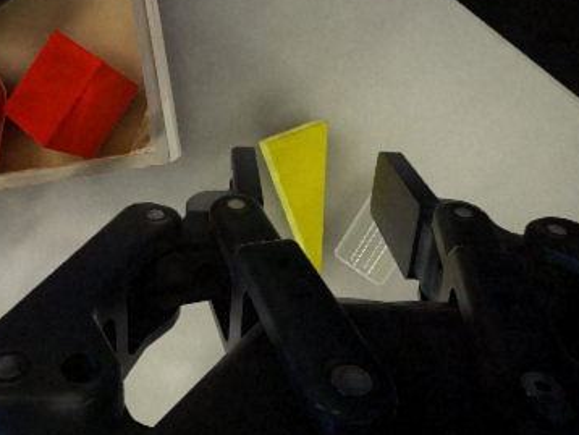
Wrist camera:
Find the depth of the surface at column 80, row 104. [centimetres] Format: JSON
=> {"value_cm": 19.5}
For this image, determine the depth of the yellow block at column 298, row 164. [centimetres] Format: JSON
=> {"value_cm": 21.9}
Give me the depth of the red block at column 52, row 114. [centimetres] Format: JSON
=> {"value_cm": 19.3}
